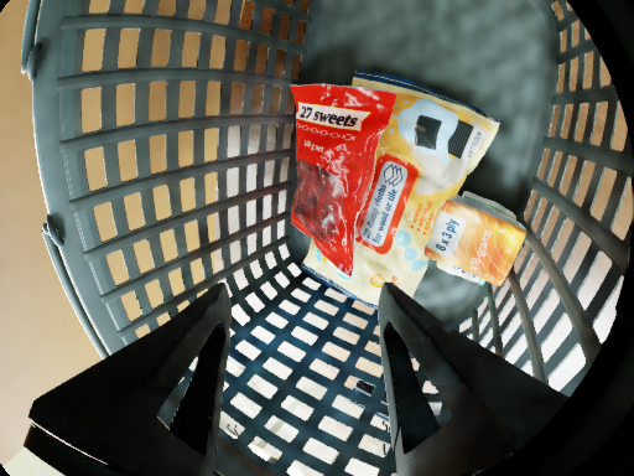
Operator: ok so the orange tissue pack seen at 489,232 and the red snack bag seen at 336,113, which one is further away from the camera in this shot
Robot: The red snack bag.
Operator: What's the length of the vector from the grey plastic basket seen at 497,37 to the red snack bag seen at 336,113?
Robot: Around 16.2 cm.
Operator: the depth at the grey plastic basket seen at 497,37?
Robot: Around 14.4 cm.
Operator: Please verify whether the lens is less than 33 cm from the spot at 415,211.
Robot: Yes.
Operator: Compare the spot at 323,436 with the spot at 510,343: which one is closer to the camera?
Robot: The spot at 510,343.
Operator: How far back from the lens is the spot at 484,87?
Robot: Around 17.0 cm.
